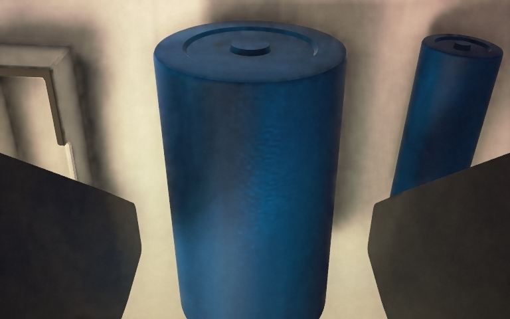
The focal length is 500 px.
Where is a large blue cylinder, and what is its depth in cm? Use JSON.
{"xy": [214, 82], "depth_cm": 7.2}
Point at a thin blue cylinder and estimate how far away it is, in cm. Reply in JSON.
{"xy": [449, 71], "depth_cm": 8.9}
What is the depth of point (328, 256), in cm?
10.1
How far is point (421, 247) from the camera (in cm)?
6.8
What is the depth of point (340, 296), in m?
0.137
